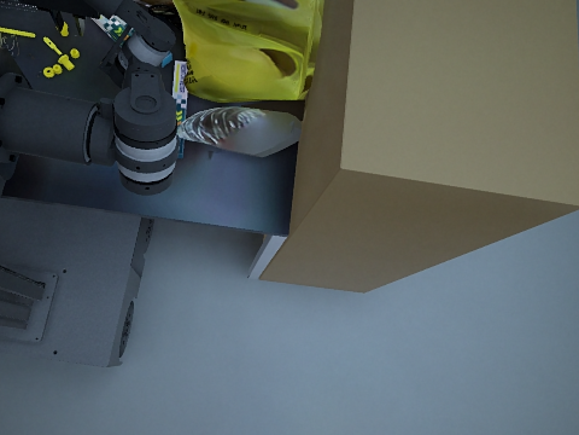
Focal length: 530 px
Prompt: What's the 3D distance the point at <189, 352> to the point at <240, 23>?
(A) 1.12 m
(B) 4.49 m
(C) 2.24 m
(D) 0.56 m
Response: A

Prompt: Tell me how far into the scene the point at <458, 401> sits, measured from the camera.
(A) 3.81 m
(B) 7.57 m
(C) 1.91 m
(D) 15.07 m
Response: C

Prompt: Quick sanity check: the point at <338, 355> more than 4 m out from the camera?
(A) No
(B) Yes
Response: A

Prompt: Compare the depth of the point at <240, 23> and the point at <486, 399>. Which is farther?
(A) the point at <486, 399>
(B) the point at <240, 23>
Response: A

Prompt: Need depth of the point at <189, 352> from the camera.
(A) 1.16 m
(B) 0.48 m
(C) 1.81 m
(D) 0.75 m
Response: C

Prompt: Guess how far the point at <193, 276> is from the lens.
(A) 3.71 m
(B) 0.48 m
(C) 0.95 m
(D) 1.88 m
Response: D

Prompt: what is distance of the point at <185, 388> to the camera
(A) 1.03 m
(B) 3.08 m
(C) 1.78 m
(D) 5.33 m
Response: C

